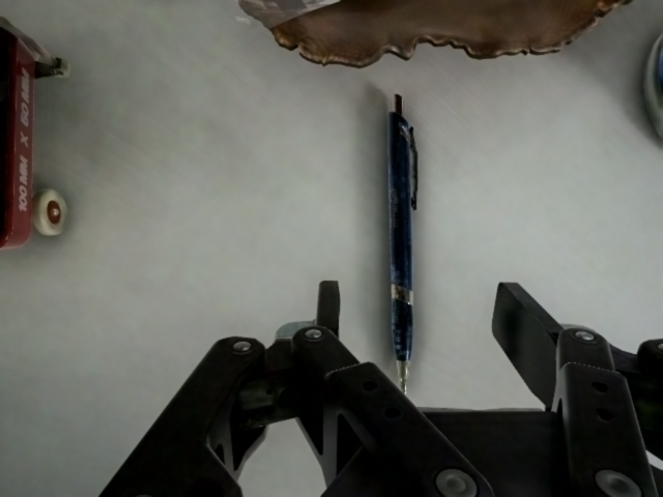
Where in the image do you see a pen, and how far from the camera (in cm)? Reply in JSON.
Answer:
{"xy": [401, 278], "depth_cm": 20.9}

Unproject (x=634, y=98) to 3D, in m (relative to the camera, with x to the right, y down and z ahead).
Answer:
(0.156, -0.077, 0.231)

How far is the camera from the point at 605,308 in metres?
0.22

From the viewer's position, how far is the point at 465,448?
0.09m

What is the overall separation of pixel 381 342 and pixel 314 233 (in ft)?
0.20

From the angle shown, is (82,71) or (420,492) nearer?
(420,492)

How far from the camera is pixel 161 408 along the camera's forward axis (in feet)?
0.70

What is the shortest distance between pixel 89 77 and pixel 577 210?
25.9 cm

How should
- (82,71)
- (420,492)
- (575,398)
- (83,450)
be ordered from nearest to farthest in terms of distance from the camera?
(420,492)
(575,398)
(83,450)
(82,71)

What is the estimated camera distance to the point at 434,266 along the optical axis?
220mm

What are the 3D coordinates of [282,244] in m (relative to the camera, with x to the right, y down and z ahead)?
(-0.024, -0.002, 0.222)

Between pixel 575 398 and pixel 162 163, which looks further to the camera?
pixel 162 163

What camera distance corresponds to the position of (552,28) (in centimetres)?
17.8

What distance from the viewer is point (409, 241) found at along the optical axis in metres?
0.21

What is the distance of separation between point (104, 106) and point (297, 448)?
197mm

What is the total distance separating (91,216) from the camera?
0.22m

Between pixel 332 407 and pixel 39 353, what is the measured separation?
0.606 ft

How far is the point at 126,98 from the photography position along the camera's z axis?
0.23m
